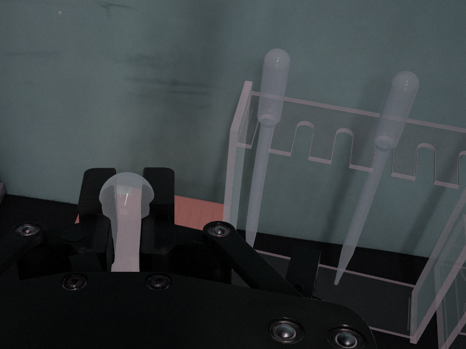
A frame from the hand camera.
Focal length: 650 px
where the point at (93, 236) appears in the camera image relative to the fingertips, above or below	below
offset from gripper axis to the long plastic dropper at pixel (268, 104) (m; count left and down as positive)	[-0.07, 0.06]
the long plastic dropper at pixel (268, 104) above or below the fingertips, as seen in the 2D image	above
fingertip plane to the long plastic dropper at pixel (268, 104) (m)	0.20
